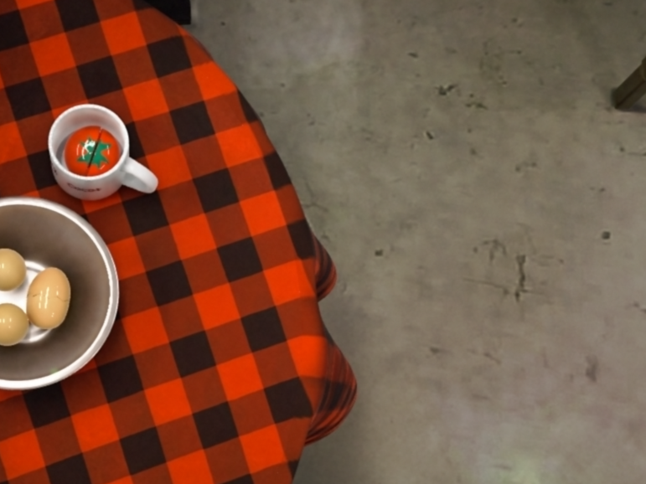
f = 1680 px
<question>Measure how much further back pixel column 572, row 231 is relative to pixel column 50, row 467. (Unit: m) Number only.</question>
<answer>0.89</answer>
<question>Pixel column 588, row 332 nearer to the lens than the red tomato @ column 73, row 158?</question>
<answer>no</answer>
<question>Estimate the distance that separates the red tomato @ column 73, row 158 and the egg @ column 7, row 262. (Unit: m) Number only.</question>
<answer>0.13</answer>
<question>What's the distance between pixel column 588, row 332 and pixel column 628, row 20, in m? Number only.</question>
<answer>0.52</answer>
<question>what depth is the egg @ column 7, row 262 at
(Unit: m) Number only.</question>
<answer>1.75</answer>
